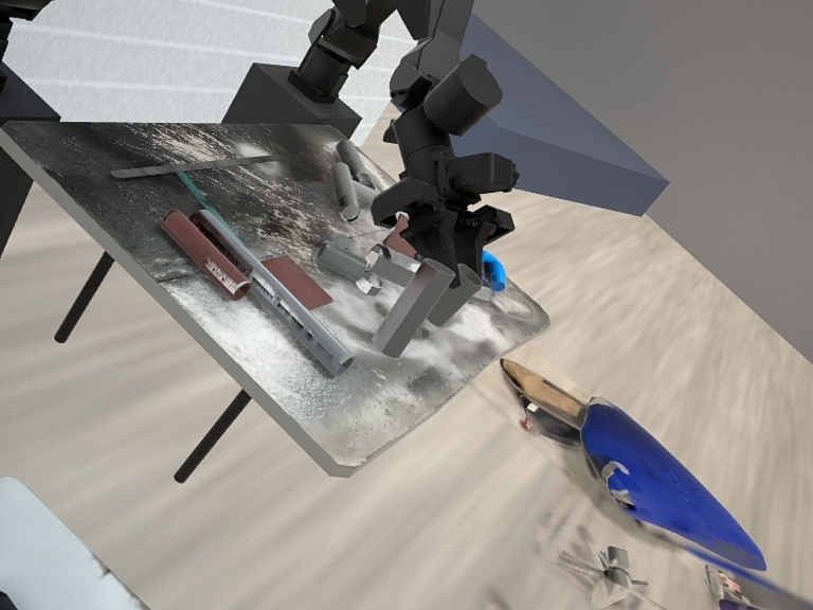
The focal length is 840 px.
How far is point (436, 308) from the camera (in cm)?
86.5
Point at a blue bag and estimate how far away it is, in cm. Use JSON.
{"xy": [613, 451], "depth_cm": 134.0}
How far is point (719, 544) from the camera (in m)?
1.382
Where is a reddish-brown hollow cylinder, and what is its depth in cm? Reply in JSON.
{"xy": [180, 222], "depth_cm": 74.9}
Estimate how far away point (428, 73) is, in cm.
92.6
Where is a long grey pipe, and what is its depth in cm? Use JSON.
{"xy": [332, 362], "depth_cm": 72.3}
